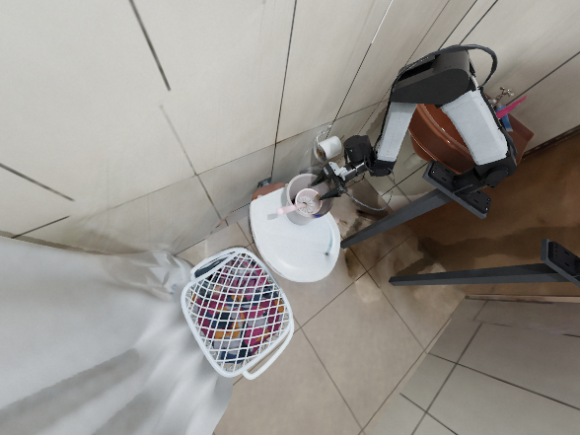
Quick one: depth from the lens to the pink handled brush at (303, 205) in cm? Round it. The camera is 72 cm from the pink handled brush at (303, 205).
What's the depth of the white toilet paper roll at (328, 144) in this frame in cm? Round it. I'd estimate 87 cm.
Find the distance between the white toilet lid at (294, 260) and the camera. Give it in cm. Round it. It's about 79 cm away.
